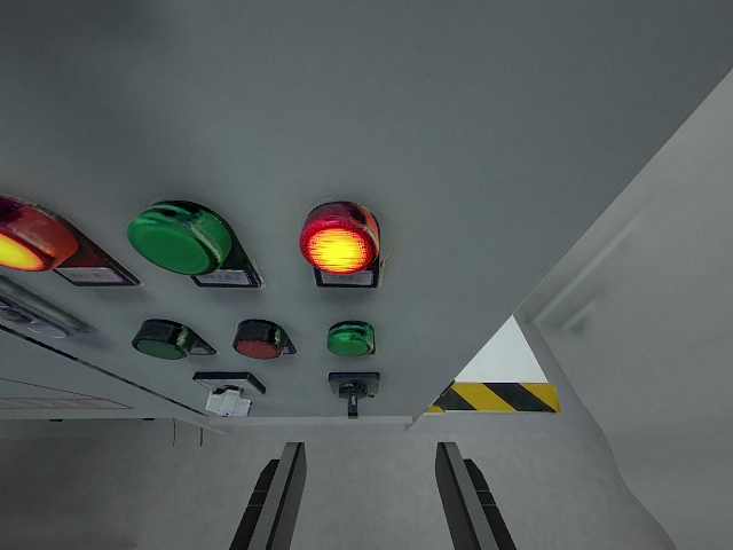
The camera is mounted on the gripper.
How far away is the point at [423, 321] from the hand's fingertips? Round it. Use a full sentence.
The Euclidean distance from the gripper fingertips to the point at [423, 321] is 8 cm.

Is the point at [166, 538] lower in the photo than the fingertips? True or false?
True.

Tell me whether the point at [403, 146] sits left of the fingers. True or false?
False.

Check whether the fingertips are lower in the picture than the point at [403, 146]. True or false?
True.

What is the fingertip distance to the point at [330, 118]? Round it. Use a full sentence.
The distance from the fingertips to the point at [330, 118] is 13 cm.

